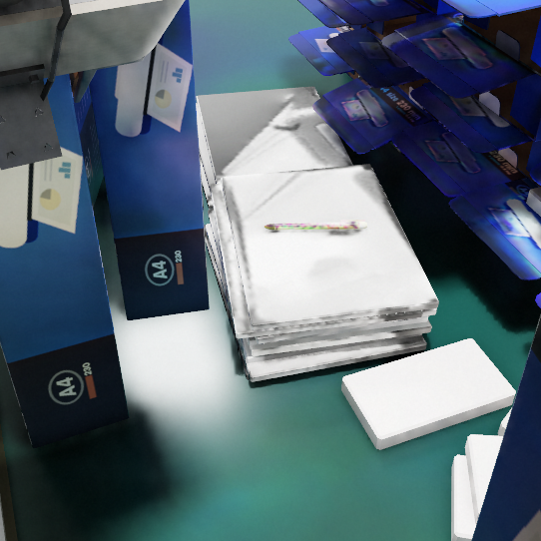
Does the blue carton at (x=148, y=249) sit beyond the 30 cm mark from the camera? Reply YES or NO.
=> YES
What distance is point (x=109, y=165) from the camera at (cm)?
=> Approximately 55.6 cm.
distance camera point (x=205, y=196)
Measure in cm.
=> 79.6 cm.
